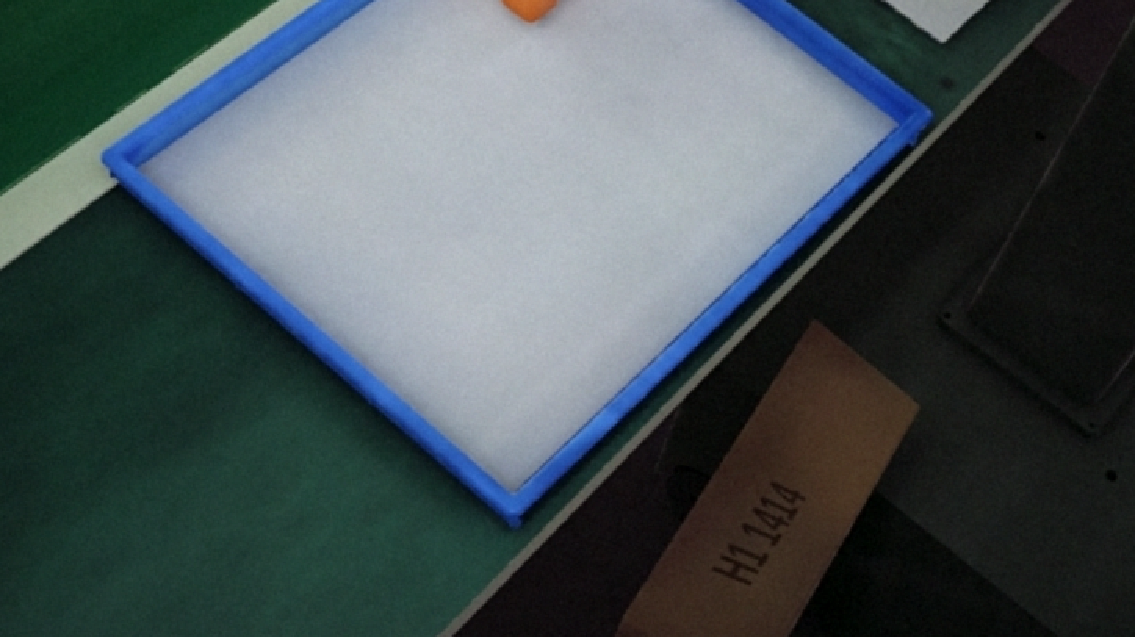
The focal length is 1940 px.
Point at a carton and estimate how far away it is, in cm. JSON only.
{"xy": [810, 468], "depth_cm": 150.5}
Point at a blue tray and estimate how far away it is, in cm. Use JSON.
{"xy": [348, 5], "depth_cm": 133.5}
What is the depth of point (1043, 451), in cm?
175.1
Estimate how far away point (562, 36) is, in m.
1.367
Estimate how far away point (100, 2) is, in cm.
132.7
